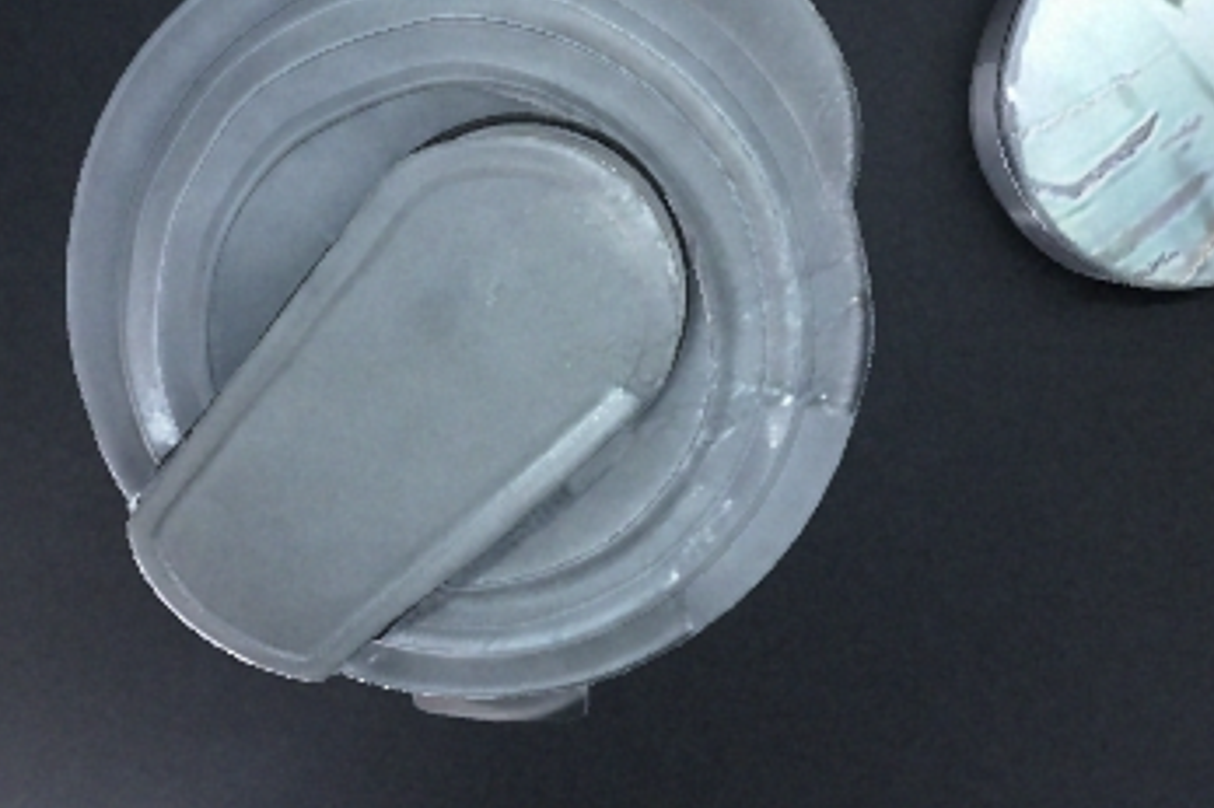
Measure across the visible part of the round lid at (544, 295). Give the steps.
Actual span ~ 8.5 cm
Edges: (66, 295), (870, 295)
Span in pixels = 870 - 66 = 804 px
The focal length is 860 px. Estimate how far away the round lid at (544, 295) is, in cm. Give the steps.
Depth = focal length * actual span / span in pixels = 860 * 8.5 / 804 = 9.1 cm
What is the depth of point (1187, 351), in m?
0.327
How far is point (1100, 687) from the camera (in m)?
0.369
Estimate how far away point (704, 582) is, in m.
0.101
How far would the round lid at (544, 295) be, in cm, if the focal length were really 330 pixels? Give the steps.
Depth = focal length * actual span / span in pixels = 330 * 8.5 / 804 = 3.5 cm
